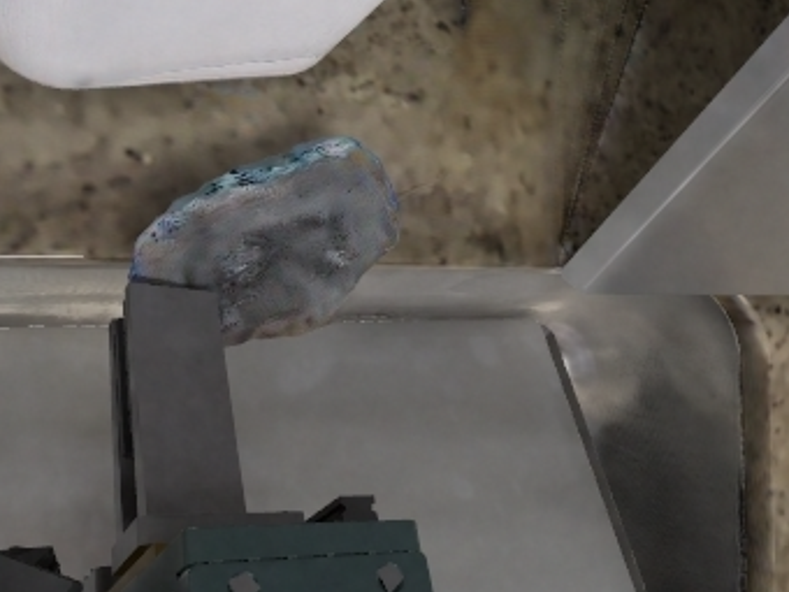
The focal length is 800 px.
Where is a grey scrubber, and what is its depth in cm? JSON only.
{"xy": [254, 247], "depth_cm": 23.3}
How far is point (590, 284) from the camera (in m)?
0.34
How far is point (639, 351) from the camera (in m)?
0.48
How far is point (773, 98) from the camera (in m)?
0.25
